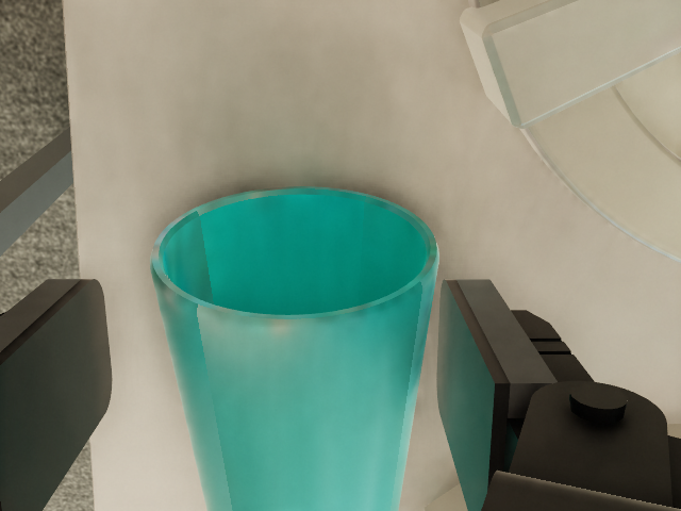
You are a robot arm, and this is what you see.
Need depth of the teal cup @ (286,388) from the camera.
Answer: I'd estimate 90 millimetres.
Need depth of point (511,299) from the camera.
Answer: I'd estimate 130 millimetres.
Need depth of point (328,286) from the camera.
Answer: I'd estimate 125 millimetres.
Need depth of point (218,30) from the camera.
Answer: I'd estimate 111 millimetres.
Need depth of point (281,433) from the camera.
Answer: I'd estimate 95 millimetres.
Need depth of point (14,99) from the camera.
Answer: I'd estimate 615 millimetres.
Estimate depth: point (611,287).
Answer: The camera is 129 millimetres from point (611,287).
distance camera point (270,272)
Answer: Point (270,272) sits about 124 millimetres away.
